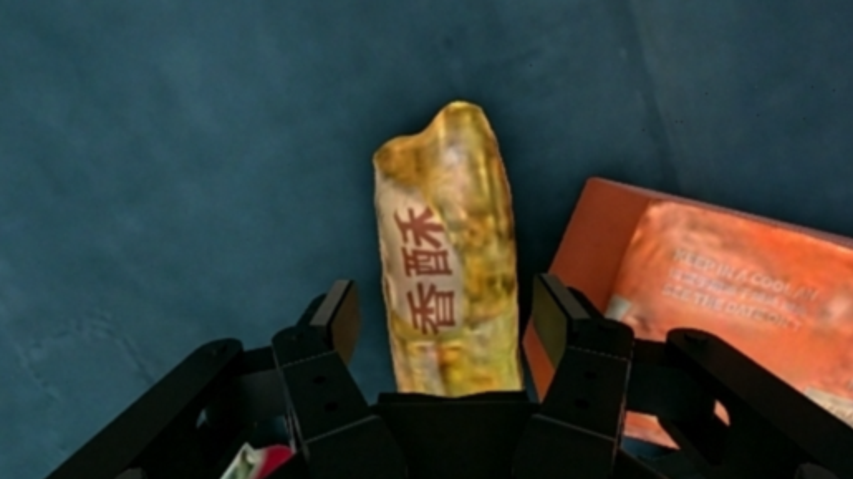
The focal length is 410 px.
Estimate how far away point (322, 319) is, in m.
0.12
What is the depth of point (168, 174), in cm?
18.4
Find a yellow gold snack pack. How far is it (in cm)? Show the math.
Pixel: (453, 275)
Edge pixels: (381, 257), (514, 244)
Size in pixels = sqrt((514 - 381)^2 + (257 - 244)^2) = 134 px
Actual size ≈ 5.2 cm
Depth = focal length * actual size / size in pixels = 410 * 5.2 / 134 = 15.9 cm
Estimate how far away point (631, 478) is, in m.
0.06
